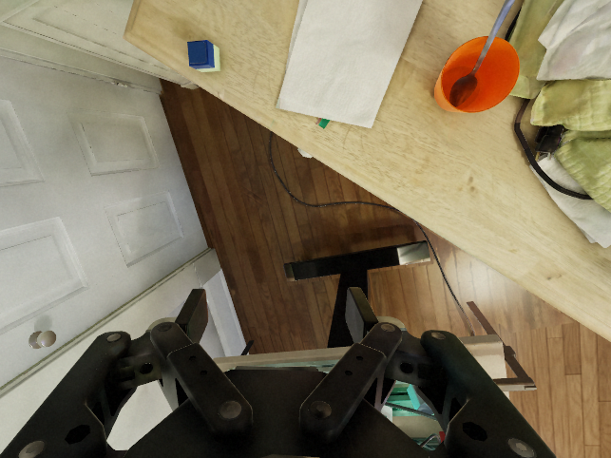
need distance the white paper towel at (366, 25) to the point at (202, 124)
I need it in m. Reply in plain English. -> Measured in 3D, the distance from the white paper towel at (366, 25) to the point at (202, 124) is 1.173 m.
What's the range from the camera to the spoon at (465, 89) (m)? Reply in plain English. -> In this image, the depth of the spoon at (465, 89) is roughly 0.430 m.
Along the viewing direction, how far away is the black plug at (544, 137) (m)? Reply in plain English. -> From where the picture was taken, the black plug at (544, 137) is about 0.432 m away.
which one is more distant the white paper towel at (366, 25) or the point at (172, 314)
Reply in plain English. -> When the white paper towel at (366, 25) and the point at (172, 314) are compared by camera distance, the farther is the point at (172, 314).
